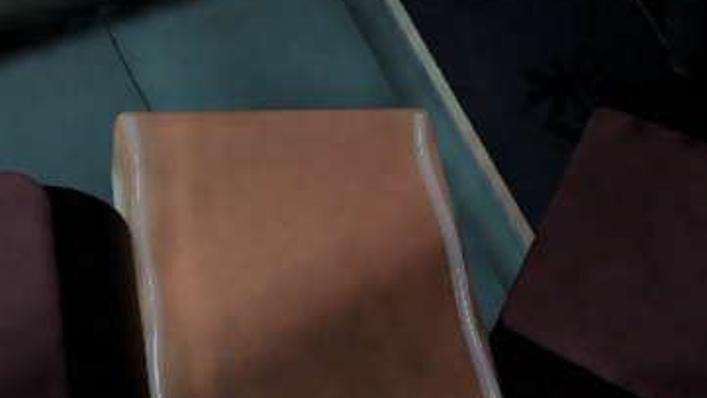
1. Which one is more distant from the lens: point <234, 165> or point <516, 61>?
Point <516, 61>
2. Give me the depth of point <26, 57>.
14.6 centimeters
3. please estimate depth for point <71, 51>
14.7 centimeters
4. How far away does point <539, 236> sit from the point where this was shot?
10.5 centimeters
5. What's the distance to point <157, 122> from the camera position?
11.3 centimeters
